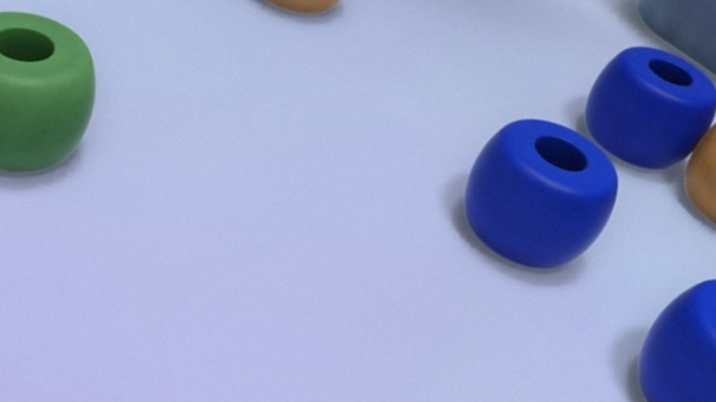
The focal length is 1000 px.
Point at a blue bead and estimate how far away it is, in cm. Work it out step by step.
Position in the image: (526, 173)
Endpoints: (474, 161), (604, 227)
Apparent size = √((604 − 474)² + (227 − 161)²) = 146 px
True size ≈ 2.8 cm
Distance = focal length × true size ÷ apparent size = 1000 × 2.8 ÷ 146 = 19.2 cm
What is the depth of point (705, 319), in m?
0.167
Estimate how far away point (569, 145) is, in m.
0.201
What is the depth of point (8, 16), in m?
0.186
